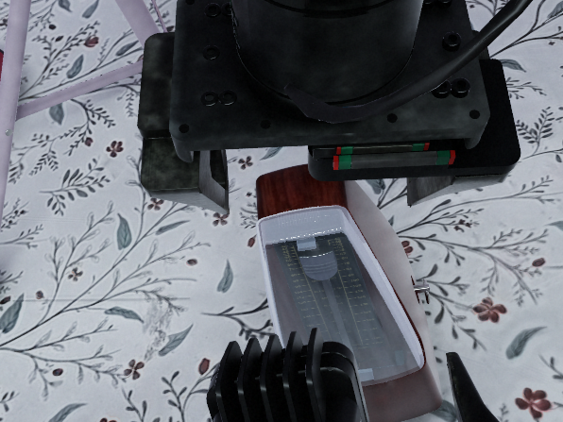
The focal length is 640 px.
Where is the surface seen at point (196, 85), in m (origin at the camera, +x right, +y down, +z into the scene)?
(-0.028, -0.041, 0.210)

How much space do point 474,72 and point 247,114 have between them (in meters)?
0.07

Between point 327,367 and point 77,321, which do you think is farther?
point 77,321

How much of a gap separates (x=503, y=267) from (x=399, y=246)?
99mm

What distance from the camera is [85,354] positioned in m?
0.48

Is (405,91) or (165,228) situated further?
(165,228)

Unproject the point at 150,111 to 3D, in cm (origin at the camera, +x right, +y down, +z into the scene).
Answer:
(-4.8, -3.6, 23.2)

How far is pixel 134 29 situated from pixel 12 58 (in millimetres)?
101

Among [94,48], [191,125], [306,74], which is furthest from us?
[94,48]

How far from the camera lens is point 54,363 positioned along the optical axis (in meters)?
0.48

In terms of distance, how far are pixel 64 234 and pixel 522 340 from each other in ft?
1.21

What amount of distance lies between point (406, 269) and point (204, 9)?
0.713 feet

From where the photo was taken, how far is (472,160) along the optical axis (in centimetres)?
21.9

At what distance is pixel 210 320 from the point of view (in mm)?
467

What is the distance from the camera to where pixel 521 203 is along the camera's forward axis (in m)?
0.45

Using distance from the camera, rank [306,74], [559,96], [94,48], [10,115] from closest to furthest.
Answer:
[306,74]
[10,115]
[559,96]
[94,48]

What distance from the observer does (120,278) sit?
50.3 cm

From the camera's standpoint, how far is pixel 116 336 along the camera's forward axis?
479 millimetres

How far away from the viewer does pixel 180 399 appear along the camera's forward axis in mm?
443

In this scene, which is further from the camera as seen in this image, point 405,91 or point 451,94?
point 451,94

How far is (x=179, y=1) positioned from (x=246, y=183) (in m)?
0.30

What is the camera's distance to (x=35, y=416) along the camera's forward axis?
463 millimetres

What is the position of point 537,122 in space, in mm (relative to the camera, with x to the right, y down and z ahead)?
(194, -67, 483)
